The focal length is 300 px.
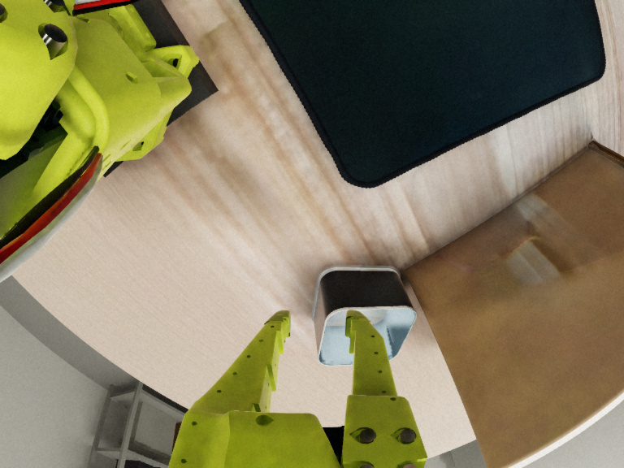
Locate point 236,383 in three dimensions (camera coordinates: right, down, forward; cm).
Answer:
(-2.5, 5.0, 9.1)

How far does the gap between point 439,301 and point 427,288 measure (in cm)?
1.5

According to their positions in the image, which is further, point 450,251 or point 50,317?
point 50,317

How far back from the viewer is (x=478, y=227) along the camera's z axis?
7.88 inches

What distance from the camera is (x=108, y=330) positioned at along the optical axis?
0.236 metres

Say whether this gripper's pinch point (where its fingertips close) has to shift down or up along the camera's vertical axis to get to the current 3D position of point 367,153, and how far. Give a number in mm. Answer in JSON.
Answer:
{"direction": "up", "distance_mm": 84}

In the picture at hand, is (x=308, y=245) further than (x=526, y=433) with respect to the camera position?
Yes

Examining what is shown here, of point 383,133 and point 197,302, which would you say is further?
point 197,302

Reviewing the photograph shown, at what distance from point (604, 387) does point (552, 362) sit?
0.109 feet

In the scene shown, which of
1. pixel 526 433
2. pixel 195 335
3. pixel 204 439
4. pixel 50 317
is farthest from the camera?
pixel 50 317

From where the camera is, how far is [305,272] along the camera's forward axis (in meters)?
0.213

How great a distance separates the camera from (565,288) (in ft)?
0.419

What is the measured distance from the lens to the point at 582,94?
0.147 meters

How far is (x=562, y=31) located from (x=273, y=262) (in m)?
0.262

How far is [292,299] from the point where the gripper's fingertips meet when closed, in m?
0.090

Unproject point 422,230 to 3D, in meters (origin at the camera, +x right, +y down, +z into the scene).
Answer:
(0.077, -0.003, 0.202)

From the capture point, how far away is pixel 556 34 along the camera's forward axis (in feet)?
0.398

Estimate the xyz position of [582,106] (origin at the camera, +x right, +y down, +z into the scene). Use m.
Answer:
(0.208, -0.098, 0.152)

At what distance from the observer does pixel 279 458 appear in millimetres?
55

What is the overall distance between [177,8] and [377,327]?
26.2 centimetres

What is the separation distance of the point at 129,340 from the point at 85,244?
4.46 inches

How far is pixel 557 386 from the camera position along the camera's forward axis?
0.325 feet

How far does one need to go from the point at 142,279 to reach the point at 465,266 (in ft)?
0.767

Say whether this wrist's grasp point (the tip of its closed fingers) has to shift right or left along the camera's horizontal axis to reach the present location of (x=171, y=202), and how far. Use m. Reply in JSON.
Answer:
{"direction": "left", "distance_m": 0.090}

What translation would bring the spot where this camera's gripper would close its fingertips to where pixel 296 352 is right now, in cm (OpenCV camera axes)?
(-1.7, 7.1, 12.7)

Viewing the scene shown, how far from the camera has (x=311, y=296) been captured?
0.226 metres

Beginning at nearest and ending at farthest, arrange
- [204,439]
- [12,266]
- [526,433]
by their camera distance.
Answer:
[12,266] < [204,439] < [526,433]
